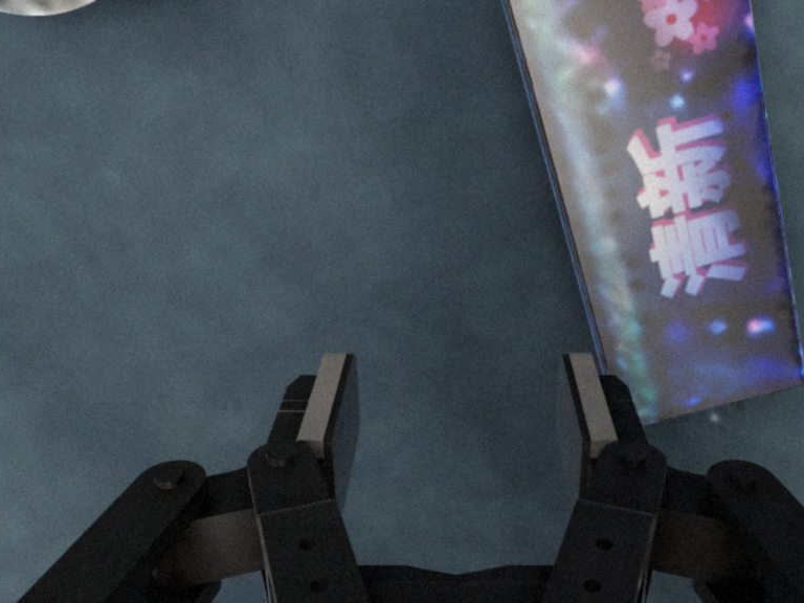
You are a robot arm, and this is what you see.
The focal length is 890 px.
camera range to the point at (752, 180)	20.9 cm
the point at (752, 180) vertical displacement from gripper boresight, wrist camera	4.2 cm up
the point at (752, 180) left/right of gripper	right
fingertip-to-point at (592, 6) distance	9.0 cm
